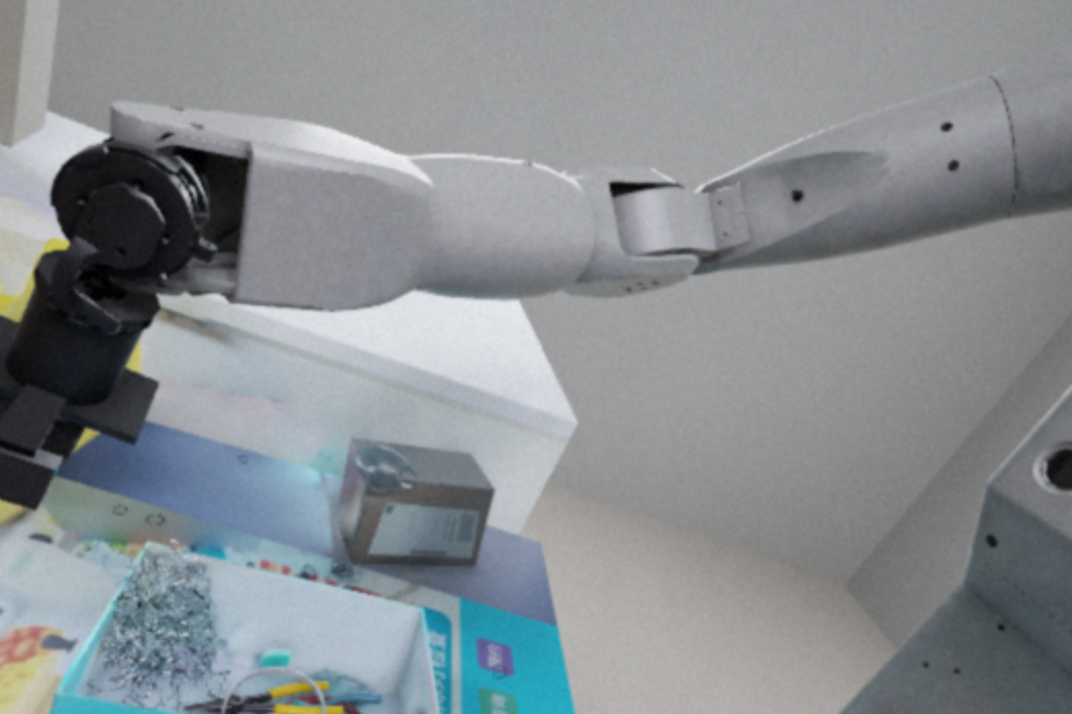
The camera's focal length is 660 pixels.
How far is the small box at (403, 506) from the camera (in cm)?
85.7
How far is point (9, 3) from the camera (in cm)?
90.9
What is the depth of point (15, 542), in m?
0.639
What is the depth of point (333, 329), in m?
0.885
